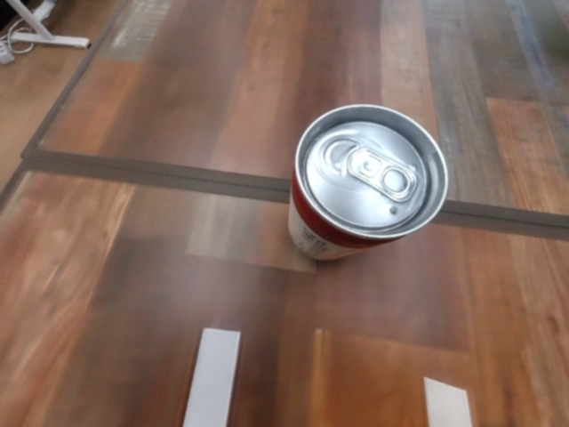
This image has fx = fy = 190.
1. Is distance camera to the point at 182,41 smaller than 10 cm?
Nope.
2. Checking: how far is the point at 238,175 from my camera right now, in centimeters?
Its depth is about 16.4 cm.
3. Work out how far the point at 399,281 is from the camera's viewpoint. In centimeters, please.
Approximately 13.8 cm.
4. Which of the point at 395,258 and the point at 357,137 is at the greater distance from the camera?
My answer is the point at 395,258.
